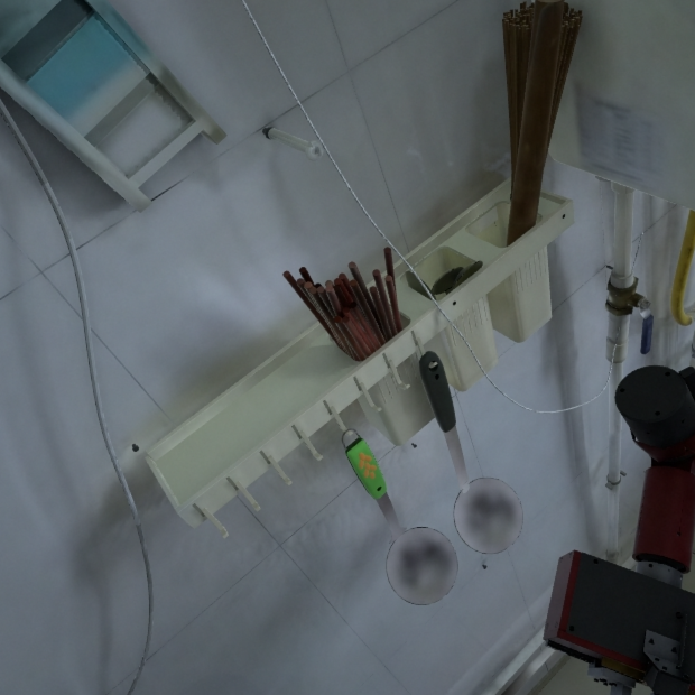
the green handled steel ladle at (x=429, y=573) z distance from camera (metres) = 0.799
distance from camera to the dark handled steel ladle at (x=492, y=530) (metres) = 0.830
farther item, point (x=112, y=55) vs the cream wall rack at (x=434, y=323) = cream wall rack at (x=434, y=323)
depth of the brown wooden rolling pin at (x=526, y=159) (metres) = 0.587
point (x=624, y=394) depth from viewpoint (metres) = 0.559
distance camera to point (x=472, y=518) (metres) = 0.832
nearer the camera, point (x=555, y=84) or point (x=628, y=309) = point (x=555, y=84)
point (x=691, y=122) camera range (metres) = 0.518
